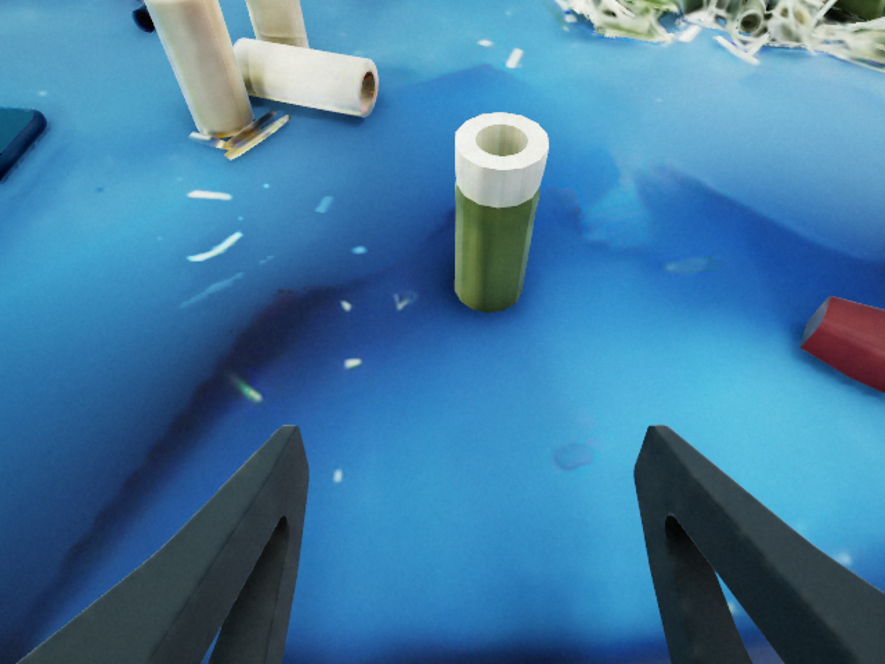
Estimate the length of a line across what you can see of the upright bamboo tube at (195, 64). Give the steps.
Real size ≈ 2.8 cm
Edges: (174, 74), (233, 49)
Size in the image = √((233 - 174)² + (74 - 49)²) = 64 px
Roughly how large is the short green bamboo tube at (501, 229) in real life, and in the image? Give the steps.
Real size ≈ 6.8 cm
Edges: (501, 112), (501, 311)
Size in the image = 311 - 112 = 199 px
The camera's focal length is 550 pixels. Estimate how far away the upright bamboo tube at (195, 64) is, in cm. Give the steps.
Depth = focal length × real size / size in the image = 550 × 2.8 / 64 = 24.1 cm
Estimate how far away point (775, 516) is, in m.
0.070
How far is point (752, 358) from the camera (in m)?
0.189
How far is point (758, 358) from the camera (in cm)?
18.9
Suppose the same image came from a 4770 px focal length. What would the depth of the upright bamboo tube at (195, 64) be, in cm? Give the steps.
Depth = focal length × real size / size in the image = 4770 × 2.8 / 64 = 208.7 cm
